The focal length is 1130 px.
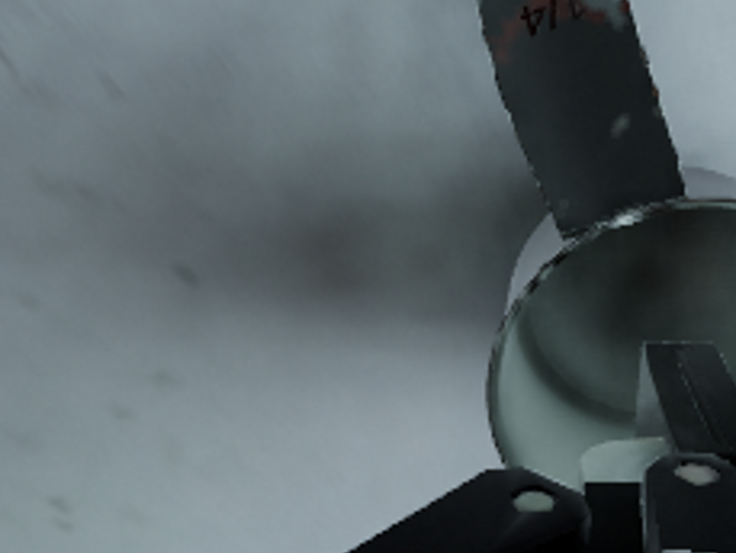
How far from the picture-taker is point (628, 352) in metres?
0.185

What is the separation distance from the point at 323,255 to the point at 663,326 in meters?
0.057

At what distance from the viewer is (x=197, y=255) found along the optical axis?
181 millimetres

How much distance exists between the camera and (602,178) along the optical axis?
0.466 feet

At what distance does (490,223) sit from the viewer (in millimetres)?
180

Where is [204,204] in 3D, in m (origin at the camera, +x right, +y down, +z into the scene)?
(-0.024, -0.011, 0.173)

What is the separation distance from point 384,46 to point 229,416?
8.1cm

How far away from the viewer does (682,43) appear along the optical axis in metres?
0.159

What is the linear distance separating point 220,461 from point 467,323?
0.056m

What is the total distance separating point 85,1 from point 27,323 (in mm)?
61

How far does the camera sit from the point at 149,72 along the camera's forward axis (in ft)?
0.513

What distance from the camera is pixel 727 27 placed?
158mm

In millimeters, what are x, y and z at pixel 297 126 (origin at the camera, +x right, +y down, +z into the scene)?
(-10, -22, 165)

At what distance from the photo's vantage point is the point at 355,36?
0.155 metres

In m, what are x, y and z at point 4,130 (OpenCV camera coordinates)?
(-0.050, -0.021, 0.162)

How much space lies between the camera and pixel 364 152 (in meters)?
0.169

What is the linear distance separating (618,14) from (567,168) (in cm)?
2.0

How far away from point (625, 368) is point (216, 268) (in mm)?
69
